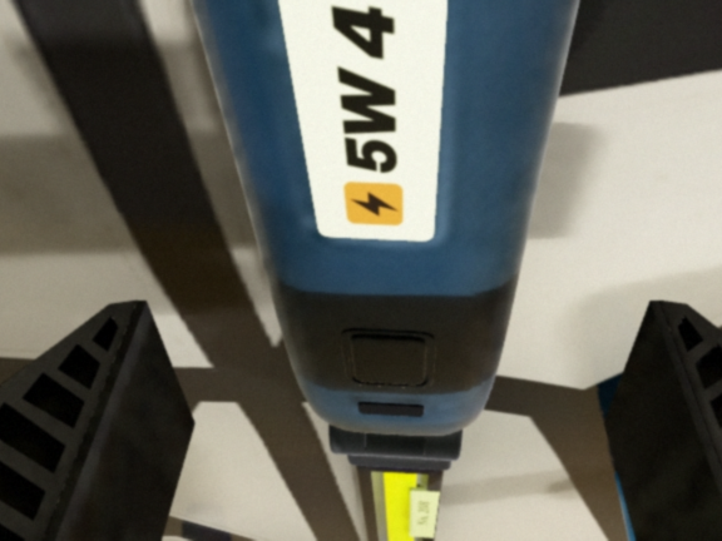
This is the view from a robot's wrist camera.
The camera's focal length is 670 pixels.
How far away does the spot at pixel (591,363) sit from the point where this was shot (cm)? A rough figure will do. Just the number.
17
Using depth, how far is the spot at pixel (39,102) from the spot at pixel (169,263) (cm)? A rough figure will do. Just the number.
4
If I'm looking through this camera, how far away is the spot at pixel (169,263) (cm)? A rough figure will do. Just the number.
14
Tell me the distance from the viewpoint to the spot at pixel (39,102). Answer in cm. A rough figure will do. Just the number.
11
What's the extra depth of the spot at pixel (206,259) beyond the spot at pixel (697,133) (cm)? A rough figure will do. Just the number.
3
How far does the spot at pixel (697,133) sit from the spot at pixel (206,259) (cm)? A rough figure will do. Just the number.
10
